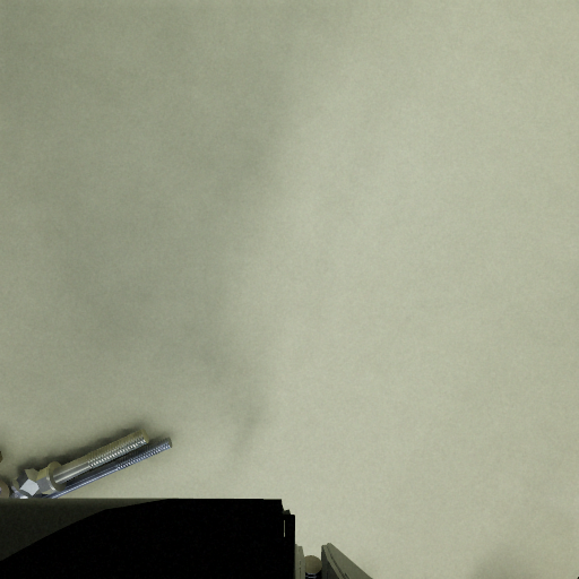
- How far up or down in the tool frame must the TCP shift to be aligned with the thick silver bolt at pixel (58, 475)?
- Move 1.1 centimeters down.
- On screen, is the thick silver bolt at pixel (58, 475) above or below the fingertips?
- In the 2D image, the thick silver bolt at pixel (58, 475) is above the fingertips.
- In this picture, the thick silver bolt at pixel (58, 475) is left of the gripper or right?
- Left, no doubt.
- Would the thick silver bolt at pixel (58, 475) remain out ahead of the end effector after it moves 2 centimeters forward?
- yes
